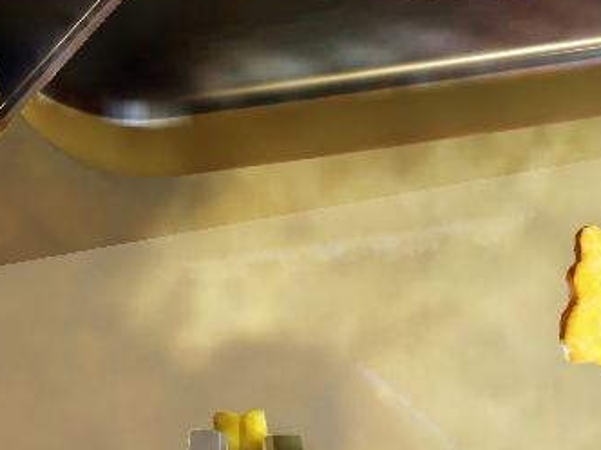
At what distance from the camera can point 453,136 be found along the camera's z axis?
23.8 cm

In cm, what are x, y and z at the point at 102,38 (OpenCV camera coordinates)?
(-3.7, -3.5, 20.0)

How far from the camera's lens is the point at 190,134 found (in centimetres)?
21.1

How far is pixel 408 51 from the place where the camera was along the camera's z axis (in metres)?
0.20

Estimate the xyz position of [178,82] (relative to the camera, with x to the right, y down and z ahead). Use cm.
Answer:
(-2.2, -2.6, 19.9)

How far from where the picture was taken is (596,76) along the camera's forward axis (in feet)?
0.71

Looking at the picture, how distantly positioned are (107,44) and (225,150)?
36 millimetres

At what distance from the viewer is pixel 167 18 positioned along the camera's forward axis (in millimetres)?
201

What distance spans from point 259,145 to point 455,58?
4.5 centimetres

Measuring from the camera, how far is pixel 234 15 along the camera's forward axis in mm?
201

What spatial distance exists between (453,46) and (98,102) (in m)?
0.07

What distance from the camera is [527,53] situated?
7.96 inches

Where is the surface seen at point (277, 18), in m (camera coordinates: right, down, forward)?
(-0.004, -0.038, 0.201)

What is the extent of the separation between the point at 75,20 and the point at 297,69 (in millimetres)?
53

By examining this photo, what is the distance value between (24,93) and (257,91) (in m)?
0.05

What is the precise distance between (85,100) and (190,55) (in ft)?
0.07

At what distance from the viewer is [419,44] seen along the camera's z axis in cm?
20.1

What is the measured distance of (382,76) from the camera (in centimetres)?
20.1
